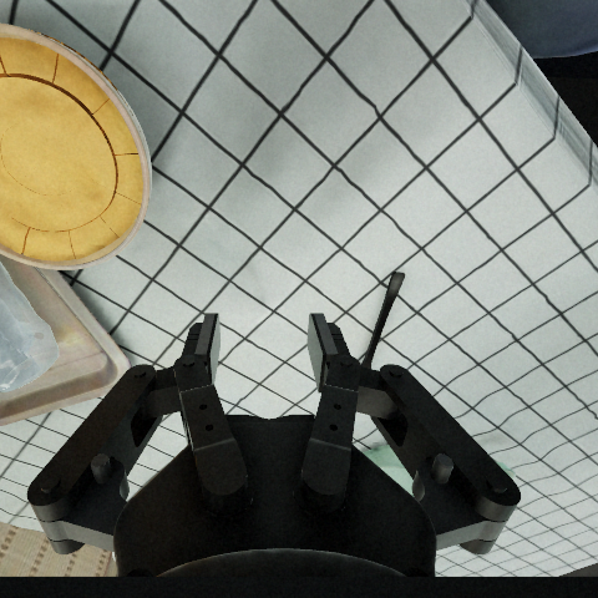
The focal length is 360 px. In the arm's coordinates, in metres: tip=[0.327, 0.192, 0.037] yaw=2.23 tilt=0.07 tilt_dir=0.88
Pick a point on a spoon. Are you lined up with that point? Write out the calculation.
Spoon: at (391, 289)
Where the gripper would land: (259, 251)
Gap right in the image ~ 0.105 m
Gap up in the image ~ -0.032 m
Image right, in the arm's axes = (cos(yaw), sin(yaw)) = (cos(2.23), sin(2.23)) = (-0.612, 0.790)
Image up, in the arm's axes = (-sin(yaw), cos(yaw)) = (-0.790, -0.612)
Move = gap right * image right + gap up * image up = 0.105 * (-0.612, 0.790) + (-0.032) * (-0.790, -0.612) = (-0.039, 0.103) m
Target = tip + move = (0.327, 0.192) + (-0.039, 0.103) = (0.288, 0.295) m
Length of the move = sqrt((-0.039)**2 + 0.103**2) = 0.110 m
Lined up (within 0.02 m)? 0.110 >= 0.02, so no
